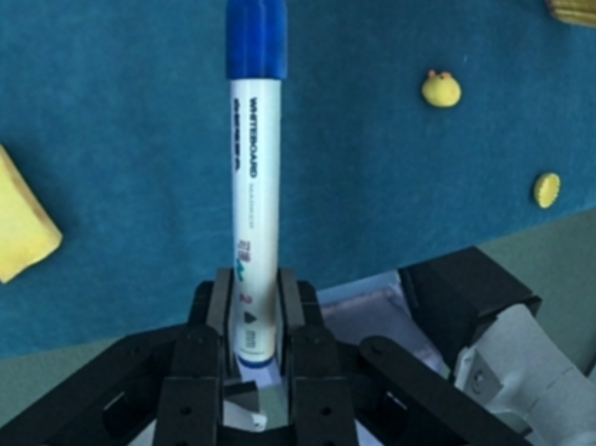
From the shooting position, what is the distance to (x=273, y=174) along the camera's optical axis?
0.388ft

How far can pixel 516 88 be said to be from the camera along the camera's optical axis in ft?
1.19

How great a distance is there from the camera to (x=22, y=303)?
27.5cm

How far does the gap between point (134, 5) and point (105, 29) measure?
27mm

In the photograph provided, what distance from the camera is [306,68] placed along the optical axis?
0.28m

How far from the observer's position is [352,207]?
353 millimetres

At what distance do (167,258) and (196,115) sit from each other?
12.5cm

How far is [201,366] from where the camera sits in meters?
0.09

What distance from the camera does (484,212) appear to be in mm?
423

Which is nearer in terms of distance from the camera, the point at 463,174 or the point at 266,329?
the point at 266,329

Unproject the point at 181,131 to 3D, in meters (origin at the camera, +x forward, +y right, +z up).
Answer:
(0.271, -0.086, 0.070)

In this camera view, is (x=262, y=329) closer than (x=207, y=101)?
Yes

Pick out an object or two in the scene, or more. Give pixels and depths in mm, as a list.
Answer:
- small yellow round shell [543,197]: 447 mm

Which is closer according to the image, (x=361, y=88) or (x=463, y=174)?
(x=361, y=88)

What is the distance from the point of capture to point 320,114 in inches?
11.95

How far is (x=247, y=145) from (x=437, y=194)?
0.32 m

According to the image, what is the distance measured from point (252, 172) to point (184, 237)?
211mm

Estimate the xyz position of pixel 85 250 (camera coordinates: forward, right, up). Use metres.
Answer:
(0.280, -0.177, -0.021)
